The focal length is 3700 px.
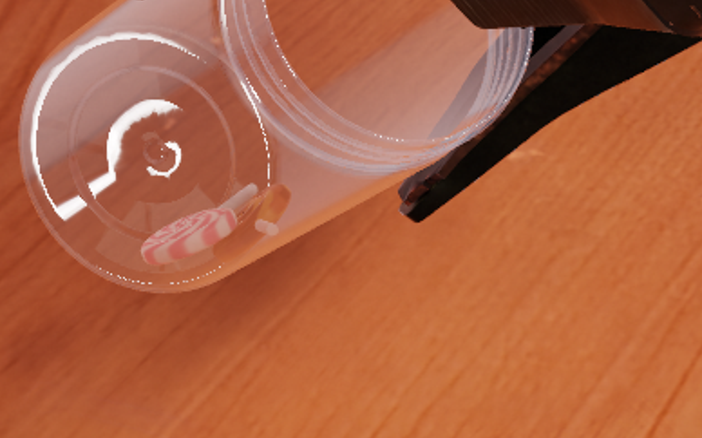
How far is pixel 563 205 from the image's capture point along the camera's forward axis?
2.874 ft

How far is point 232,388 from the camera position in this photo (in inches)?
32.34

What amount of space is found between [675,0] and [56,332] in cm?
31.0

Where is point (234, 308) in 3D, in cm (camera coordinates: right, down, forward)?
(-2.7, 2.0, 84.2)

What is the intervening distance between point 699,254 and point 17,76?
0.570 feet

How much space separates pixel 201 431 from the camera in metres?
0.810

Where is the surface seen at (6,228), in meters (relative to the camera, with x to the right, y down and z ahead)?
(-0.080, 0.002, 0.861)

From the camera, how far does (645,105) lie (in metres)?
0.907

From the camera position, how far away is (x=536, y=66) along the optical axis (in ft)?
2.381

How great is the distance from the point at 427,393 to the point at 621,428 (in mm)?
44

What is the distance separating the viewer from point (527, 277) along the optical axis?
85.5 centimetres

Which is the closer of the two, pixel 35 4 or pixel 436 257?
pixel 436 257

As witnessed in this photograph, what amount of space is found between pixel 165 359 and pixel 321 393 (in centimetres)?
3.6

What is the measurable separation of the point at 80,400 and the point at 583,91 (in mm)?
154

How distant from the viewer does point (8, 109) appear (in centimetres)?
89.6

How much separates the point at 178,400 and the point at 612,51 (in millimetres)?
150

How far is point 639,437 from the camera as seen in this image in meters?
0.814

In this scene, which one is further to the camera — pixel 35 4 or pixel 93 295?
pixel 35 4

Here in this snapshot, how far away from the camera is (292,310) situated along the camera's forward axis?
84.3cm

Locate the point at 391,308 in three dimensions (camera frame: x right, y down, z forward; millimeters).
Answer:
(9, 20, 845)
